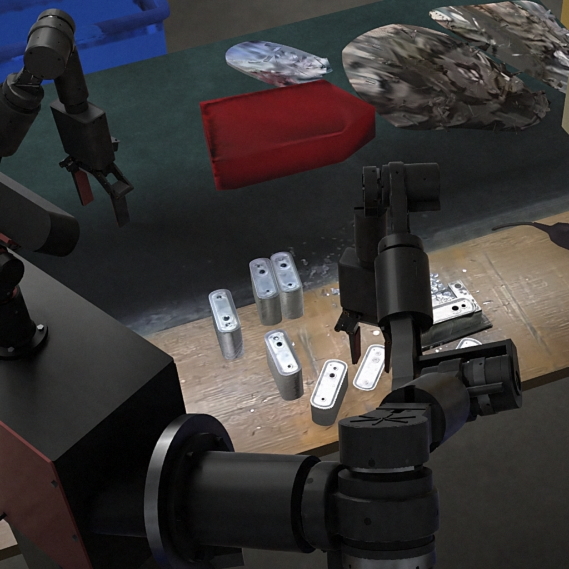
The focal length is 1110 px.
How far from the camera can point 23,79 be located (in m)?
1.654

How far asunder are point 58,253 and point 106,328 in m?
0.141

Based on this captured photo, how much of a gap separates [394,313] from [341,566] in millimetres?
421

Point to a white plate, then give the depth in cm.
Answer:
[369, 372], 180.6 cm

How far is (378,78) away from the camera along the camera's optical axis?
2.335 metres

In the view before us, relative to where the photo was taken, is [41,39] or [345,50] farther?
[345,50]

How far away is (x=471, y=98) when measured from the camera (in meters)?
2.231

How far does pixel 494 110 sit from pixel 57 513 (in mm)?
1377

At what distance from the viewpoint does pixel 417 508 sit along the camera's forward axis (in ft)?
3.284

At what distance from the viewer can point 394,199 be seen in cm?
149.1

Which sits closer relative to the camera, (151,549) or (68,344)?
(151,549)

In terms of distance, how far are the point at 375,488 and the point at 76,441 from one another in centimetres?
29.3

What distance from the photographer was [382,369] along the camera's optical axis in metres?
1.806

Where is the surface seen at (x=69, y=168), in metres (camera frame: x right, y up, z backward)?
(-0.359, 0.193, -1.855)

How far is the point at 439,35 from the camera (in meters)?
2.446

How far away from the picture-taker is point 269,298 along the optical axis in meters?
1.845

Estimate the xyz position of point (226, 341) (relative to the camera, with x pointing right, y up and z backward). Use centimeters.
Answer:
(-9.5, -9.3, -181.3)
